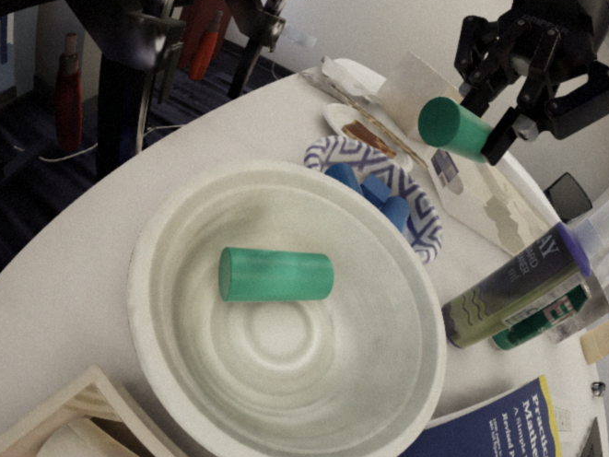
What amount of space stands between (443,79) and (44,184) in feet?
4.478

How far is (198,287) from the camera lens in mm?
140

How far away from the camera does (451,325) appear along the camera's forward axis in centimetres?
21.2

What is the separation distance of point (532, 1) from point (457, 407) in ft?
1.044

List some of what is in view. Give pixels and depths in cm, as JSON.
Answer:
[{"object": "green block", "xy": [300, 284], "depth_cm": 14.7}, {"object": "white bowl", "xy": [386, 386], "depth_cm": 12.6}, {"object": "green cylinder", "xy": [453, 125], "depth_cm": 12.4}, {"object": "spray bottle", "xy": [563, 267], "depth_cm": 13.5}]

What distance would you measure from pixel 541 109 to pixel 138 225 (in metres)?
0.254

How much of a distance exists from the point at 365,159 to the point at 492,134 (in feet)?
0.520

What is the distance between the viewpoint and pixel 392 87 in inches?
20.62

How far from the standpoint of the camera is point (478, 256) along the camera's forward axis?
0.353 meters

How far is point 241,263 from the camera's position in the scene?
133 mm

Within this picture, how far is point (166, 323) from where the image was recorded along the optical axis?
87 mm

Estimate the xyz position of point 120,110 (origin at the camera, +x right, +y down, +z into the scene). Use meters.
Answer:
(-0.216, -0.138, 0.258)

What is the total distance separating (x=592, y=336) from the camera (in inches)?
16.10

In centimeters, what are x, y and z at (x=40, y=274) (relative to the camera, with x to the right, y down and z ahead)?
(-14.4, 2.5, 10.4)

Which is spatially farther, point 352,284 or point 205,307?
point 352,284

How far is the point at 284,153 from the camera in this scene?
0.892 feet
